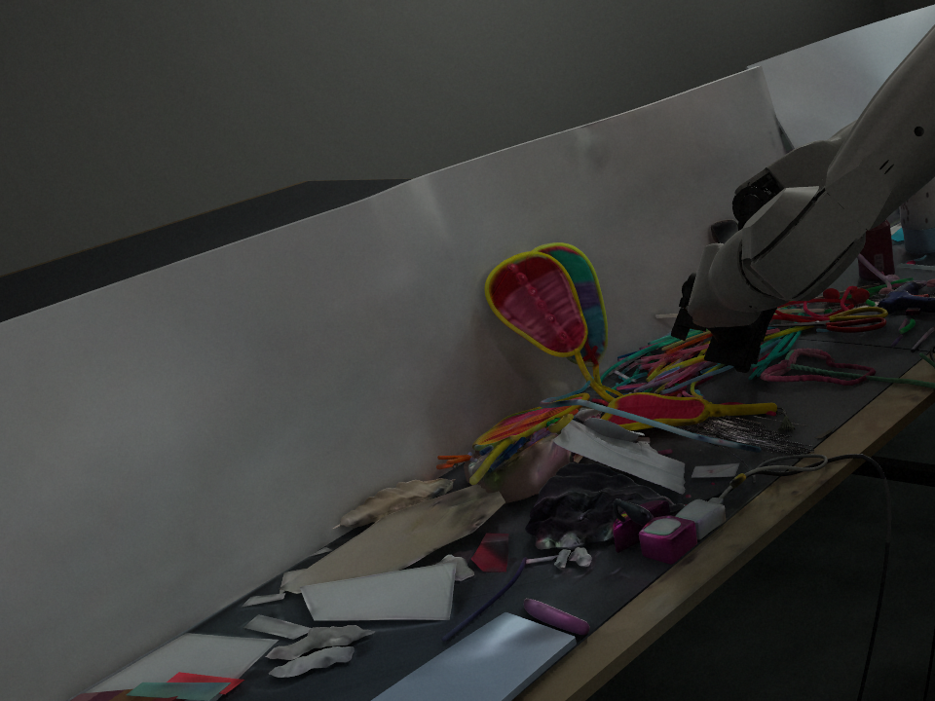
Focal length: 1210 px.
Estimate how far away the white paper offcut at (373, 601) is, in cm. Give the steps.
Actual size ≈ 17.2 cm
Opposite edges: (309, 611), (453, 590)
Size in pixels = √((453 - 309)² + (611 - 590)²) = 146 px
Depth = focal length · actual size / size in pixels = 1210 · 17.2 / 146 = 142.5 cm
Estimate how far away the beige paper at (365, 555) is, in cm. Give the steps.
Actual size ≈ 29.2 cm
Opposite edges: (292, 592), (493, 492)
Size in pixels = √((493 - 292)² + (592 - 492)²) = 225 px
Depth = focal length · actual size / size in pixels = 1210 · 29.2 / 225 = 157.0 cm
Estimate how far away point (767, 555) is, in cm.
290.6
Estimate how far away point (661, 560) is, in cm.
142.0
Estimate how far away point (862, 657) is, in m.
2.449
